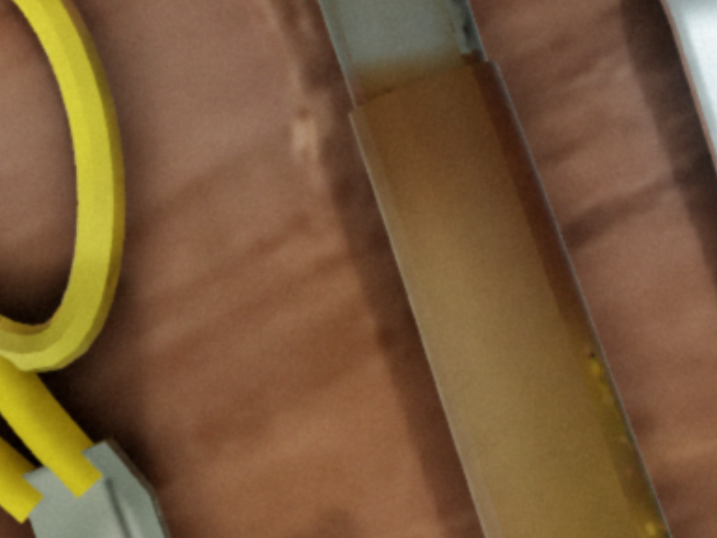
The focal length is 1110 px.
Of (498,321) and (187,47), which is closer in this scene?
(498,321)

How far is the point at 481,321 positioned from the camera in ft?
0.56

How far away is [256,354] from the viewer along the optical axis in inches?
7.87

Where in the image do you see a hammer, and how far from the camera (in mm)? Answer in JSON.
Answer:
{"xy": [416, 116], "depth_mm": 168}

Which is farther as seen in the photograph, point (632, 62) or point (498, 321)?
point (632, 62)

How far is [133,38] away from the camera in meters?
0.20

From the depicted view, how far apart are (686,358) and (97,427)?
106 mm

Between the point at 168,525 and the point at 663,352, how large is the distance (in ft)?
0.31

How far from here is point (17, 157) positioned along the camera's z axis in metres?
0.20

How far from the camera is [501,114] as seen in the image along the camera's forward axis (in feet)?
0.56

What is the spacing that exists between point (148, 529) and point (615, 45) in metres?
0.12

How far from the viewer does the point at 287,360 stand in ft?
0.66

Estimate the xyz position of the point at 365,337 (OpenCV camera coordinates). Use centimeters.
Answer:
(0.1, 1.2, 19.9)

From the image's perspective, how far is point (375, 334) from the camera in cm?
19.9

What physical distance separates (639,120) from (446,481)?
0.240 ft

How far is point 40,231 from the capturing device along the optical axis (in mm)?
201

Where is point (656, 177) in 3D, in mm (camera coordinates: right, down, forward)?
(53, -16, 195)
